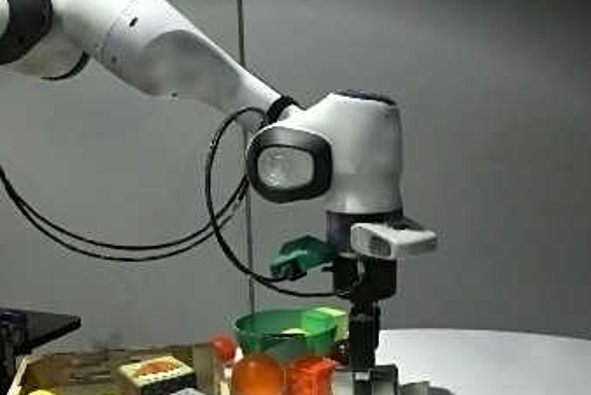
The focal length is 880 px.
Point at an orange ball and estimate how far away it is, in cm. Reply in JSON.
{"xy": [258, 373], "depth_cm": 115.2}
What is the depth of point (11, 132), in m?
2.338
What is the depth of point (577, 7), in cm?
187.3
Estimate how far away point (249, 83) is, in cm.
111.1
